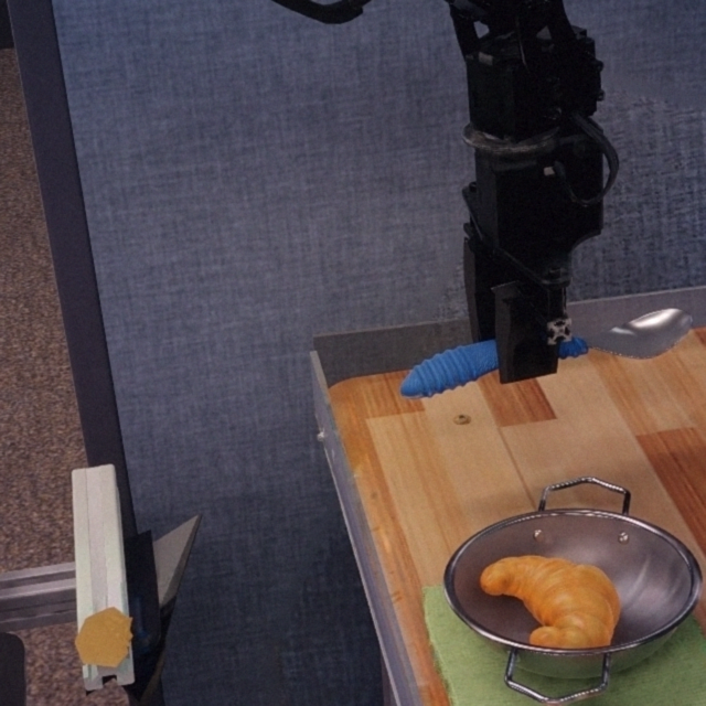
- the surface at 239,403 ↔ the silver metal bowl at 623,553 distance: 0.269m
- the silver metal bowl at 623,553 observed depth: 0.657m
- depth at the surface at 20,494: 1.701m
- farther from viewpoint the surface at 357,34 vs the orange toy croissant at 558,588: the surface at 357,34
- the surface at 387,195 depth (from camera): 0.829m
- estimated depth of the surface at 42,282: 2.115m
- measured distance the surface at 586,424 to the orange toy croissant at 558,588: 0.174m
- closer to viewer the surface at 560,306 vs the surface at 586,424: the surface at 560,306
